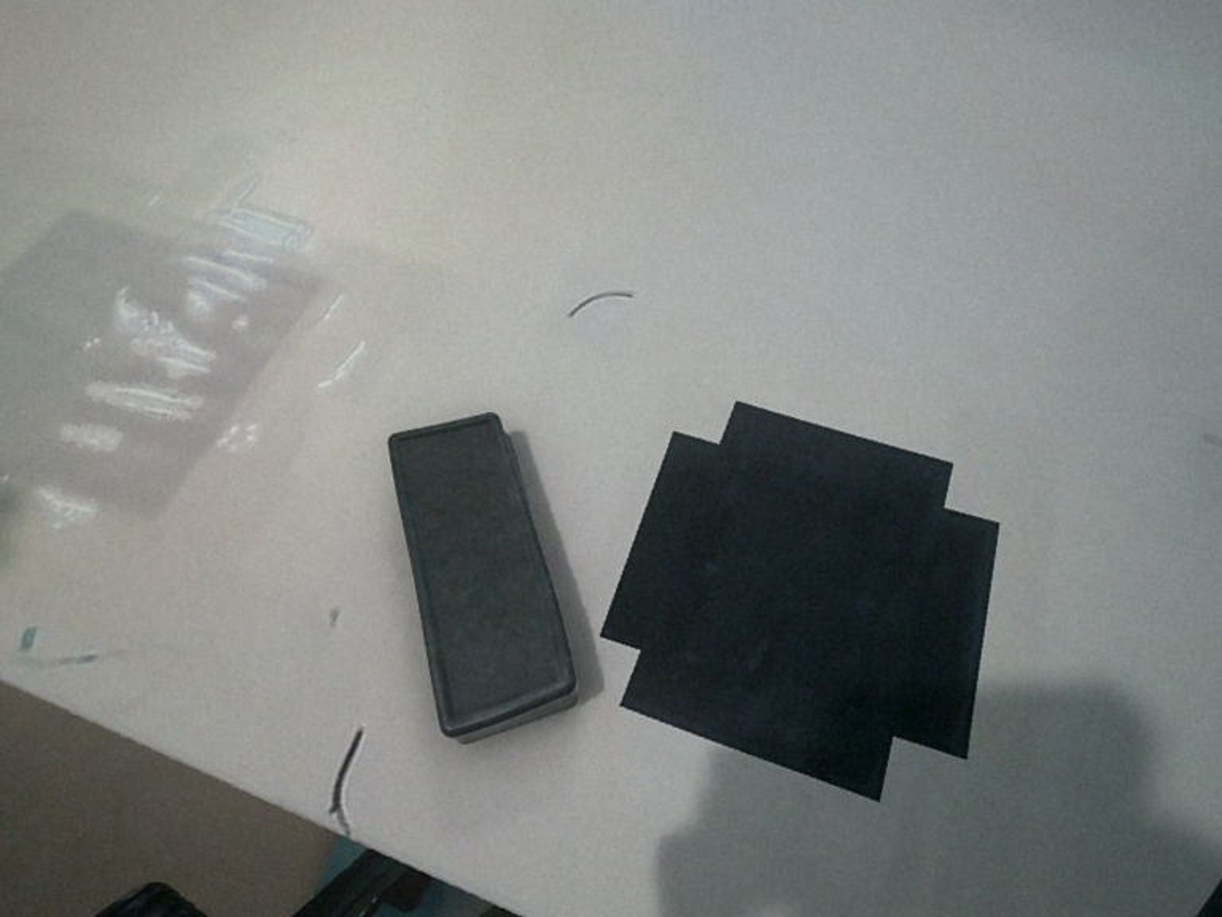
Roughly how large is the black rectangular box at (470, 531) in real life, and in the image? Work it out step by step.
True size ~ 12.9 cm
Endpoints: (446, 422), (513, 728)
Apparent size = sqrt((513 - 446)**2 + (728 - 422)**2) = 313 px
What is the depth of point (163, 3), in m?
0.53
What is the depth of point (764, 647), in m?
0.30
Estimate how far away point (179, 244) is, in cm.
41.3
